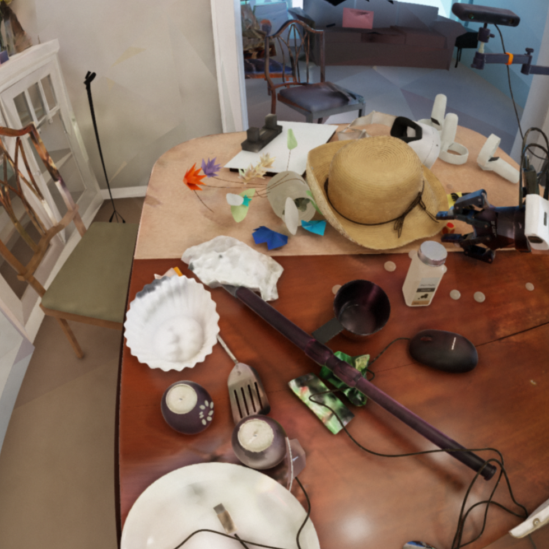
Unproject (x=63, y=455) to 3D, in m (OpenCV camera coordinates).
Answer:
(-0.813, 0.692, 1.108)

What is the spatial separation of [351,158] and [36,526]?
154.9 centimetres

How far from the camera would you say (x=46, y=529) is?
0.902 meters

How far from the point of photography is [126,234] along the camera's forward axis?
4.053 ft

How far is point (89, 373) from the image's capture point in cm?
135.4

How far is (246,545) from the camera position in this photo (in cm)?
33.4

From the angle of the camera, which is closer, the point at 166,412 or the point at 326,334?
the point at 166,412

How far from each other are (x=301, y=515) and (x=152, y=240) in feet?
1.822

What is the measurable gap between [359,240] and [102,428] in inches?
46.36

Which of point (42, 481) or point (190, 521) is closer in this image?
point (190, 521)

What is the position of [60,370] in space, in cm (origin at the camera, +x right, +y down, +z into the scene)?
(-93.3, 42.5, 136.1)

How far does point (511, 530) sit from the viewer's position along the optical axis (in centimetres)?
27.6

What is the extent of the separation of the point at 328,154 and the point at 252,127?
0.738 ft

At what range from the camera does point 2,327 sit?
3.981 ft

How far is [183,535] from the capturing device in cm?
34.1

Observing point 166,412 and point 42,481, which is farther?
point 42,481

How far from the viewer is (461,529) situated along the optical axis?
31.6cm

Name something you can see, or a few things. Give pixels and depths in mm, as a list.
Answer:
- chair (338, 98): 2051 mm
- straw hat (405, 205): 624 mm
- small dark container (367, 310): 553 mm
- dark candle holder (259, 432): 380 mm
